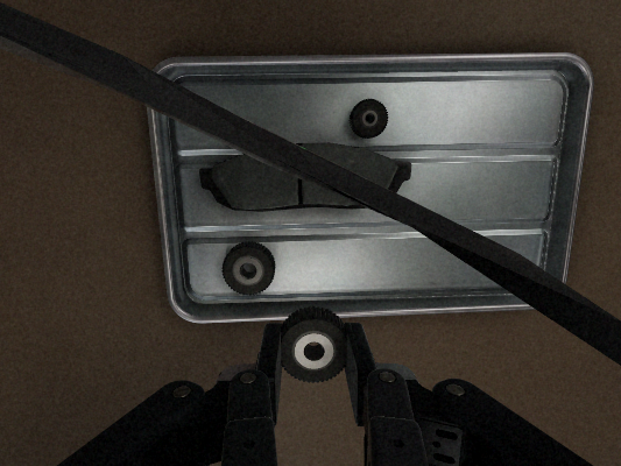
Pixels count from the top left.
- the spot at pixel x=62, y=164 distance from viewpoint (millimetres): 202
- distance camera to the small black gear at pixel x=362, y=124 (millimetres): 191
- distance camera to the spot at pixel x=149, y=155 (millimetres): 202
